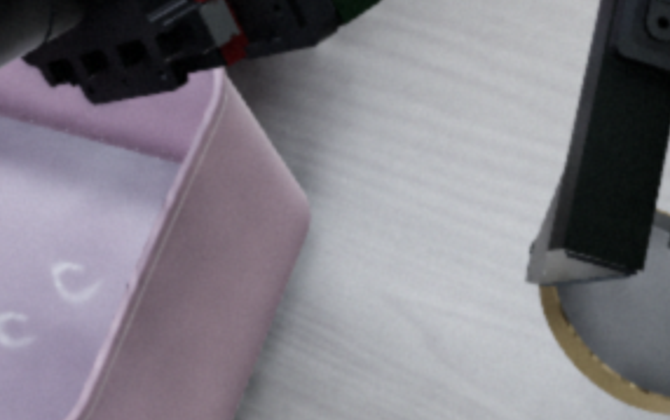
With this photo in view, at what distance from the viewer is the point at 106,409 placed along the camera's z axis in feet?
1.481

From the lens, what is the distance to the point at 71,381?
0.579m

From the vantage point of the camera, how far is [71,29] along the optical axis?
32.1 cm

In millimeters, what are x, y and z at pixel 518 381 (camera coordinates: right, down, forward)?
(71, 66, 531)

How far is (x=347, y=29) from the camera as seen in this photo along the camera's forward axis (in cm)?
61.4

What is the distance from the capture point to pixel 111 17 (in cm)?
30.2

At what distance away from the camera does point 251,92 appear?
615 mm

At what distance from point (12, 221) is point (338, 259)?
0.154 metres

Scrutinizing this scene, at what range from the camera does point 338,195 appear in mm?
583

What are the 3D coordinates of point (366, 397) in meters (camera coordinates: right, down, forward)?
(0.012, 0.074, 0.545)

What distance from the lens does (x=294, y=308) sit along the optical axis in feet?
1.865

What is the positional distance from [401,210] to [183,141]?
0.098 meters

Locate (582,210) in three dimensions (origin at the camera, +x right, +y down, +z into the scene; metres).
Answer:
(0.060, 0.000, 0.336)

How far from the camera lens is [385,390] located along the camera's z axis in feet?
1.786
